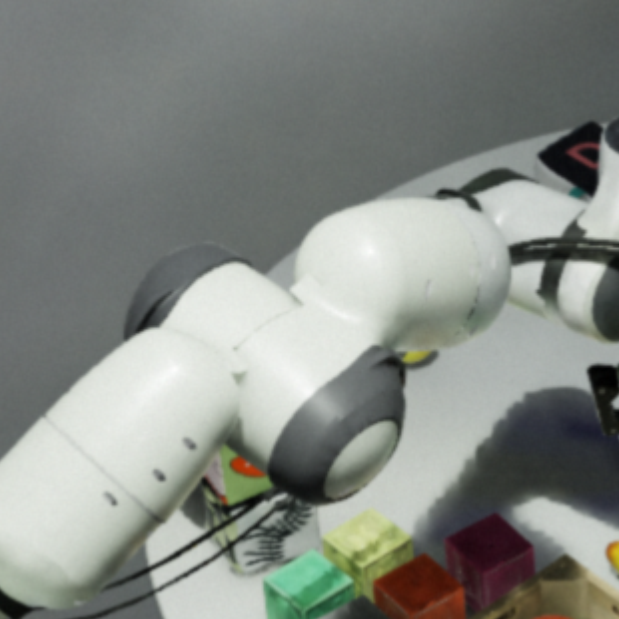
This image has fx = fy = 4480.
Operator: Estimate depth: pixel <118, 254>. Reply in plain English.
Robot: 13.7 ft or so.
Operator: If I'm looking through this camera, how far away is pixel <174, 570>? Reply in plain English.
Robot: The depth is 12.2 ft.
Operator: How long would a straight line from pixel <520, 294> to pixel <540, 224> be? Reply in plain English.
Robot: Roughly 0.2 ft.
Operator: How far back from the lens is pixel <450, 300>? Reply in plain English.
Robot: About 10.4 ft.
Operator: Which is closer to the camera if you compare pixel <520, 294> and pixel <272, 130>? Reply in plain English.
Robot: Going with pixel <520, 294>.
